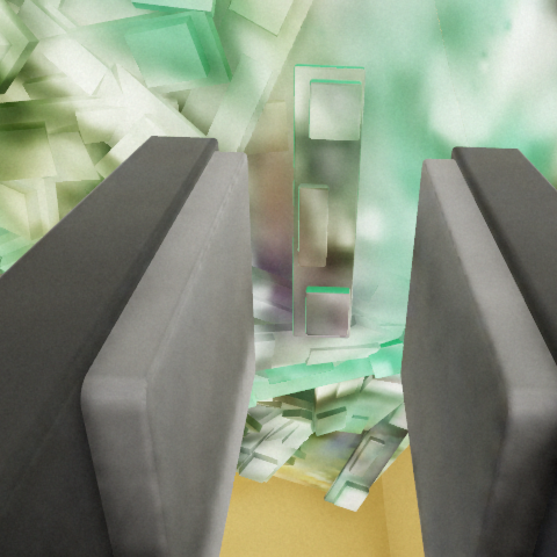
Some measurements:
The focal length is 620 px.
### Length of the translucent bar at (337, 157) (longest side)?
approx. 38 mm

